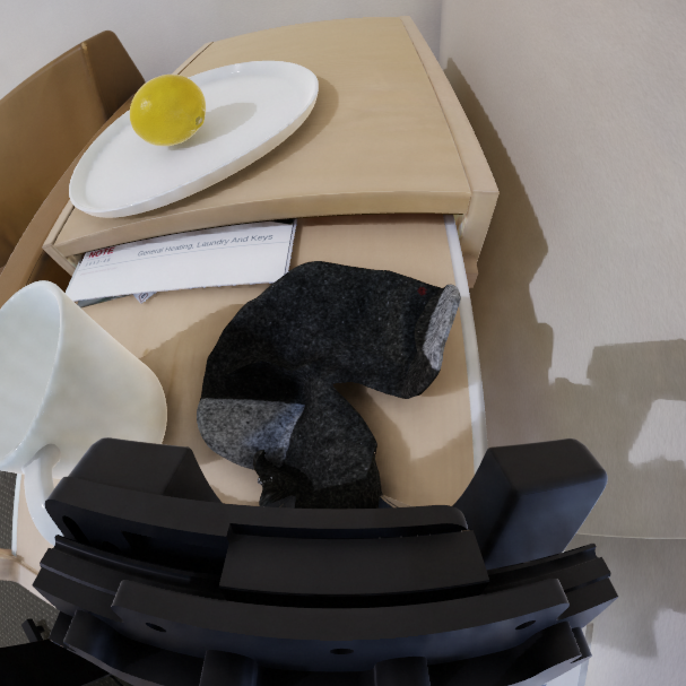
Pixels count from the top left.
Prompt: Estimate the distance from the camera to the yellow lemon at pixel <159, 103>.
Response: 202 millimetres

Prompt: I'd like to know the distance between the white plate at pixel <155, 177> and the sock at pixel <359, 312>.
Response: 208 millimetres

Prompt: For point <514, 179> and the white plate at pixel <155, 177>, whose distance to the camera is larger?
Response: Point <514, 179>

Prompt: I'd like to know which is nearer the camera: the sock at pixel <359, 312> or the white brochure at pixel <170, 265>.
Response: The sock

